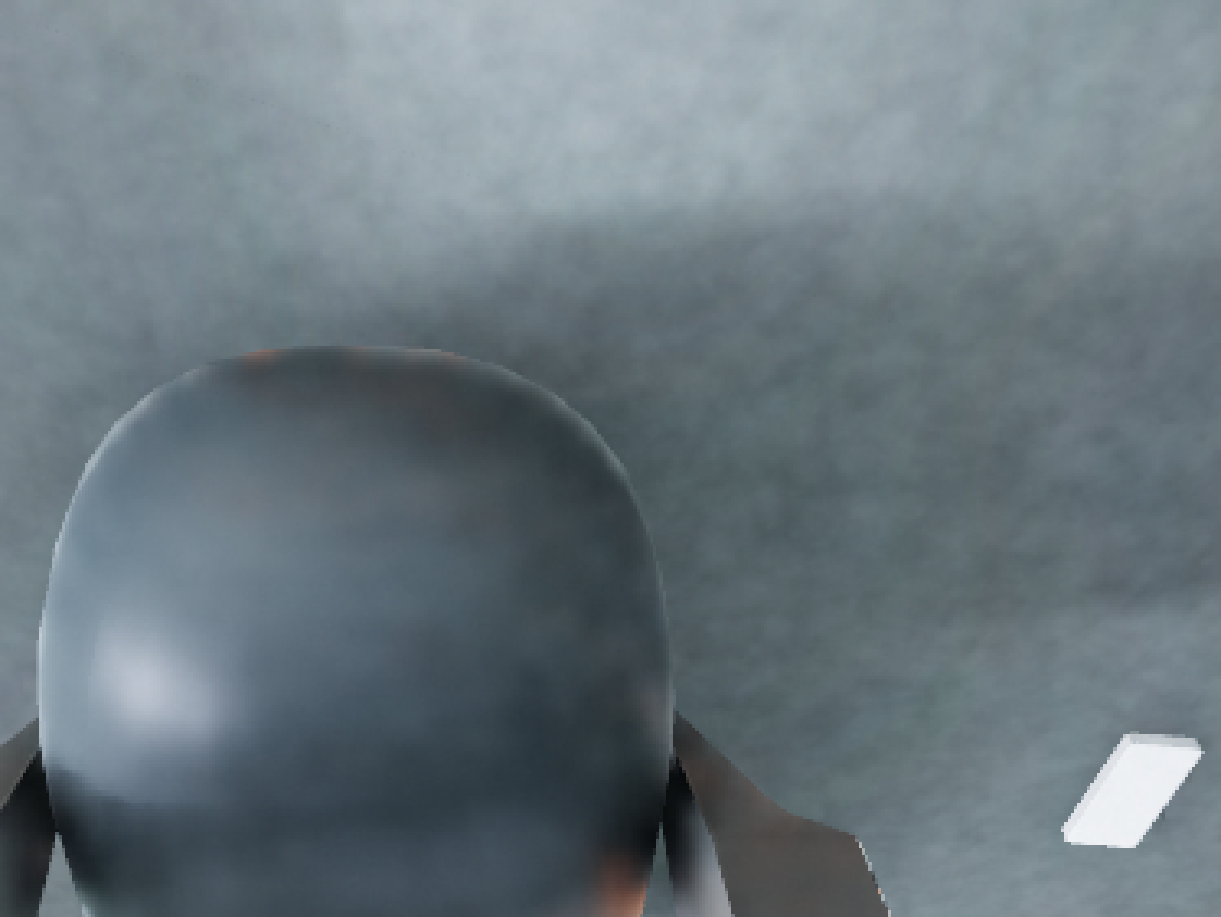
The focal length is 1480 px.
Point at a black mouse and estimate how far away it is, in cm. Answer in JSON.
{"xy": [318, 788], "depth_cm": 11.8}
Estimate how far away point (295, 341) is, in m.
0.159
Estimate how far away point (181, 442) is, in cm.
12.2
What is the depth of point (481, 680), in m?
0.116
